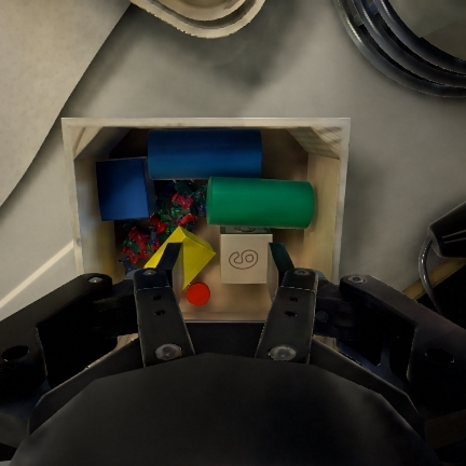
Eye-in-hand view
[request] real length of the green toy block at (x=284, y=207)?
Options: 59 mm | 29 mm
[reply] 59 mm
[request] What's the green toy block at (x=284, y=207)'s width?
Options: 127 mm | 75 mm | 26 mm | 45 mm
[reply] 26 mm
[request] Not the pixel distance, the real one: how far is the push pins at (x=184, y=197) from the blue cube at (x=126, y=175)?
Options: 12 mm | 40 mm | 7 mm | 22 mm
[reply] 40 mm
